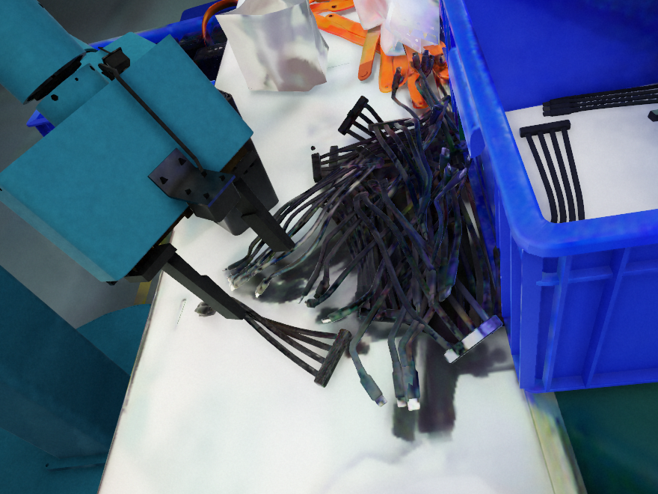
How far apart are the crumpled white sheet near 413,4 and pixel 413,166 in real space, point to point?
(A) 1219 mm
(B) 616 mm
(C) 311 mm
C

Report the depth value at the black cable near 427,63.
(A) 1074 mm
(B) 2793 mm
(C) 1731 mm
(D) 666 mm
D

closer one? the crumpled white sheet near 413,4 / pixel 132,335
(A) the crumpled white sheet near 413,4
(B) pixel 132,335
A

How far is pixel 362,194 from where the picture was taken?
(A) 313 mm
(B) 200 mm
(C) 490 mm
C

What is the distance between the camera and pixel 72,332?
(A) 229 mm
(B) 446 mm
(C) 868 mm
C

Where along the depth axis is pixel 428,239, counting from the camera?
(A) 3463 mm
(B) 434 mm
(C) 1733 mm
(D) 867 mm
B

